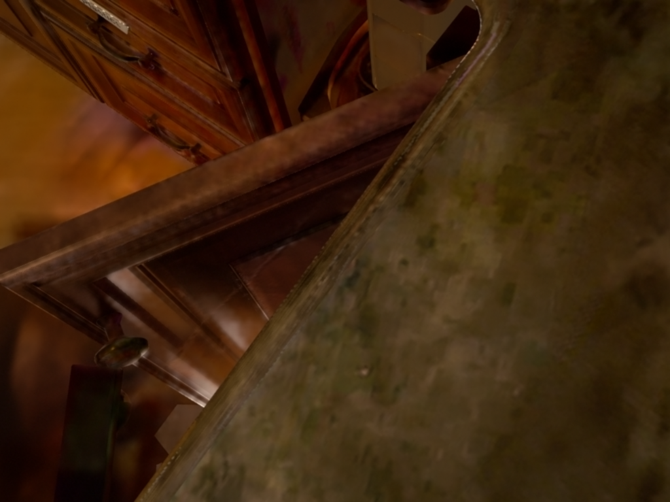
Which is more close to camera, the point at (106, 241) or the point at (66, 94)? the point at (106, 241)
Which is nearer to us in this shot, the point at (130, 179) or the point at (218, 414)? the point at (218, 414)
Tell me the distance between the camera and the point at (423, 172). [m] 0.342 metres
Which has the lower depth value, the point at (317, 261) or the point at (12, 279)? the point at (317, 261)
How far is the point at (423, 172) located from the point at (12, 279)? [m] 0.202 metres
